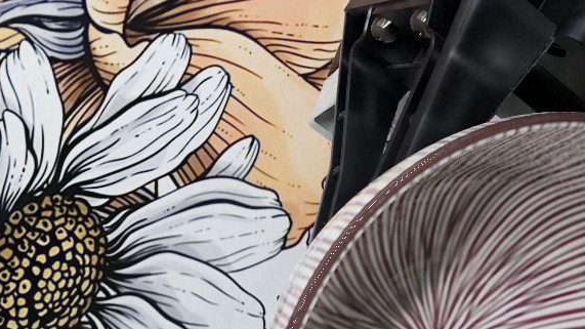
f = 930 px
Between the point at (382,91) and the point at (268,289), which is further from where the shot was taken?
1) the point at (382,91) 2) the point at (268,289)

2

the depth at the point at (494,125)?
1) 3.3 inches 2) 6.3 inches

2

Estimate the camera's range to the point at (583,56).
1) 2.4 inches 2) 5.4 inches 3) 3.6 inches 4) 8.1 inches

4

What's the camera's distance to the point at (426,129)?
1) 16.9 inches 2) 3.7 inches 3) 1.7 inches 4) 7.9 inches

4

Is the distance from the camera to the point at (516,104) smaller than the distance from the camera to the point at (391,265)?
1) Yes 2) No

2

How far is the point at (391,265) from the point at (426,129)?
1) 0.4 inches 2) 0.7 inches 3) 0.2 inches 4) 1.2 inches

4

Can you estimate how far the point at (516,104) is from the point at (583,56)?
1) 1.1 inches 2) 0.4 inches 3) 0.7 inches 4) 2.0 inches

4

